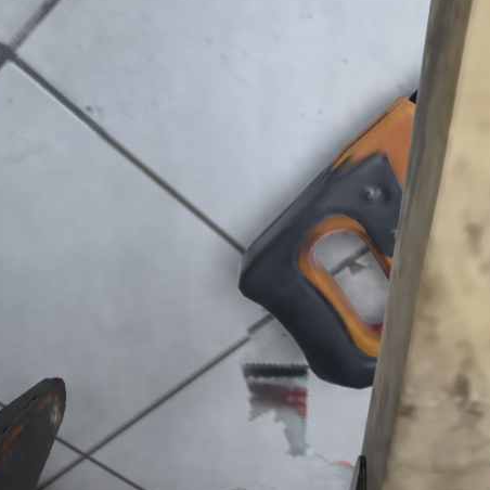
Query: How far forward of the tool tip is point (325, 183), along the tool axis? A rough figure will do.
Result: About 20 centimeters.
Query: In image terms, is point (325, 183) left of the end effector? Write 1 for yes and 0 for no.
Result: 0
Query: Quick sanity check: is point (314, 195) closer than 8 centimeters to the end effector tips? Write 1 for yes and 0 for no.
Result: 0
